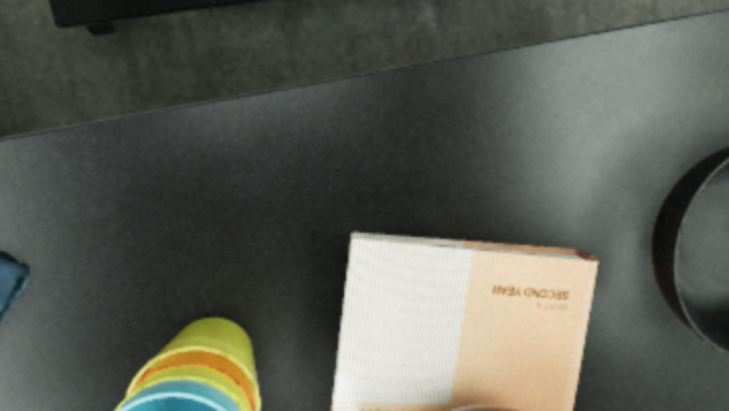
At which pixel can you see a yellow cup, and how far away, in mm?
[173,373], 322 mm

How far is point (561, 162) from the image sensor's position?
0.447 m

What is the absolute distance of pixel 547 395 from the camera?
17.13 inches

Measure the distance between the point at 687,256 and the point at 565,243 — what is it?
4.22 inches

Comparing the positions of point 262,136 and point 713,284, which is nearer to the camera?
point 262,136

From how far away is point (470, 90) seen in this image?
430mm

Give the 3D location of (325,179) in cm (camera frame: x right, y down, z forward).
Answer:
(-2.7, -1.9, 43.0)

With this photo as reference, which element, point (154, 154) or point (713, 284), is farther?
point (713, 284)

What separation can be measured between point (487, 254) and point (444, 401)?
114 millimetres

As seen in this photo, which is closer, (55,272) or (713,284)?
(55,272)

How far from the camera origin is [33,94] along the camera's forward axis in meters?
1.086

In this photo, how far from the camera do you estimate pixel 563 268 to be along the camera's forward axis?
419 millimetres

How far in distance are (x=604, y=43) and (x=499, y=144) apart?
4.44 inches

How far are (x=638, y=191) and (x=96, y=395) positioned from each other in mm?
442

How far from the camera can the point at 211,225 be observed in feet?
1.403

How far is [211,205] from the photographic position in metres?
0.425

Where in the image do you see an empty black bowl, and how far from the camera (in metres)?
[721, 245], 0.468 metres

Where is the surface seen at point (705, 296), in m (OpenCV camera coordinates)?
(0.288, 0.077, 0.470)

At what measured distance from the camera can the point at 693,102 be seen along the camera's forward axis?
0.450 metres
